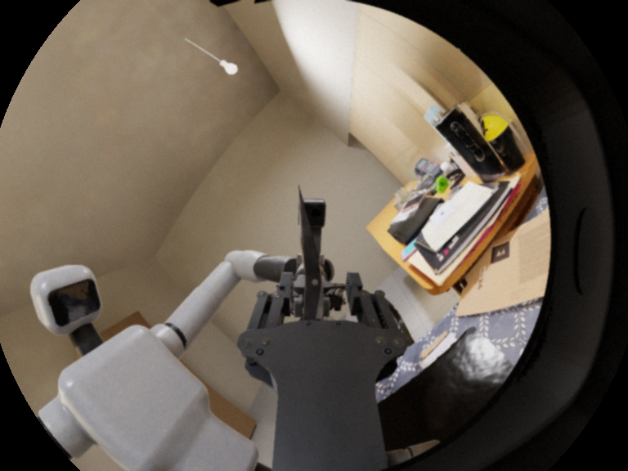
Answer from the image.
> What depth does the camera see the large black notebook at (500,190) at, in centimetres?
40.5 cm.
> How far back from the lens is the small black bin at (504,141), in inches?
16.2 in.
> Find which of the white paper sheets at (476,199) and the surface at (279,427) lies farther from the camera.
The white paper sheets at (476,199).
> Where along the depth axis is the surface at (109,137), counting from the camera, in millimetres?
1098 mm.
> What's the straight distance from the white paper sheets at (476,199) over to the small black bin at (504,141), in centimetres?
19.3 cm.
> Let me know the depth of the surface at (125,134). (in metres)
1.216 m.
